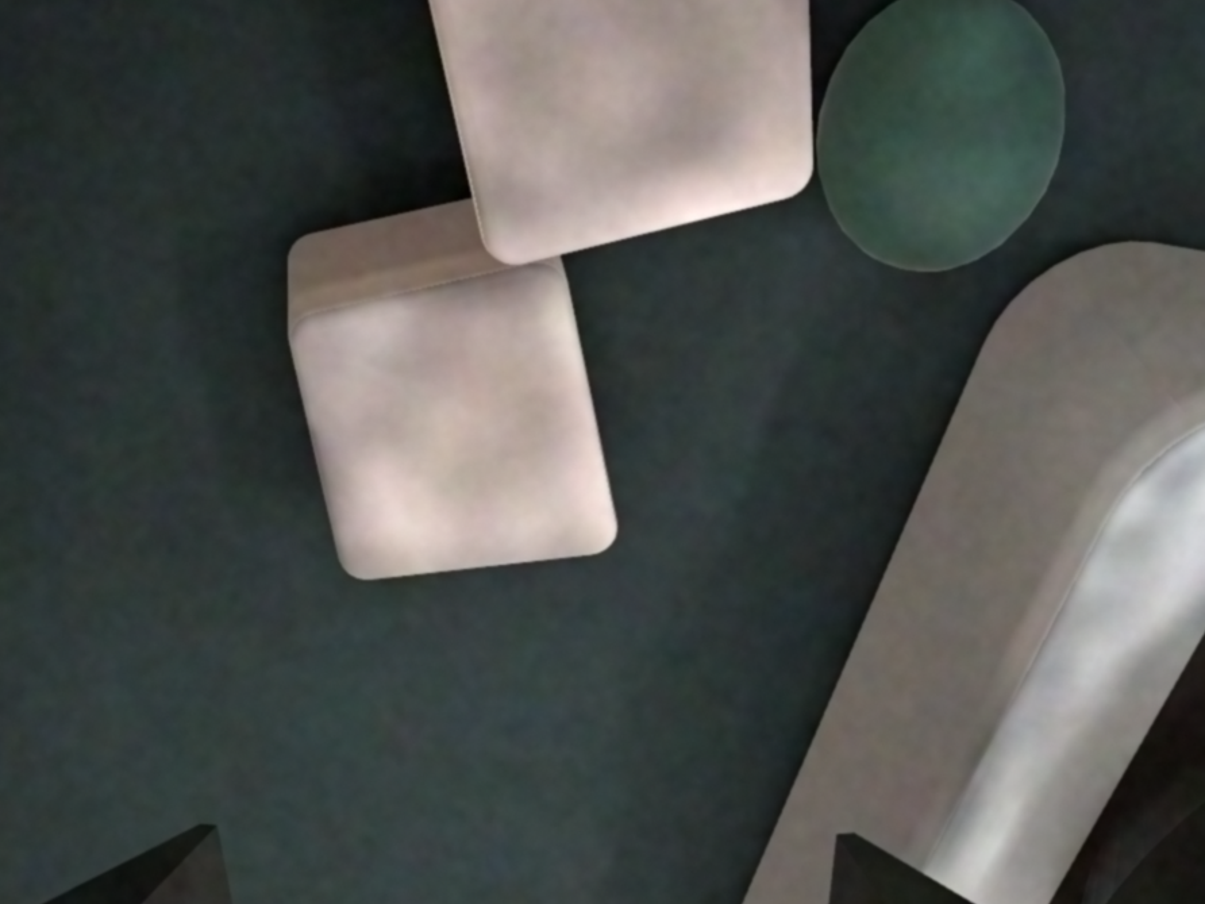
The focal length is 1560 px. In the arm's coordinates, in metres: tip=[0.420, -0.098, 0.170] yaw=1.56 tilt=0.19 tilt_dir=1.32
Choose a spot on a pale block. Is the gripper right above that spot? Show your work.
Pale block: at (677, 102)
Going straight down, the gripper lands at: (460, 402)
Error right in the picture ≈ 0.027 m
Error up in the picture ≈ 0.036 m
Picture right, in the arm's axes = (cos(yaw), sin(yaw)) = (cos(1.56), sin(1.56)) = (0.011, 1.000)
Picture up, in the arm's axes = (-sin(yaw), cos(yaw)) = (-1.000, 0.011)
Move = error right * picture right + error up * picture up = 0.027 * (0.011, 1.000) + 0.036 * (-1.000, 0.011) = (-0.036, 0.027) m
Target = tip + move = (0.420, -0.098) + (-0.036, 0.027) = (0.384, -0.071) m
Length of the move = sqrt((-0.036)^2 + 0.027^2) = 0.045 m
Lined up (within 0.02 m)? 0.045 >= 0.02, so no
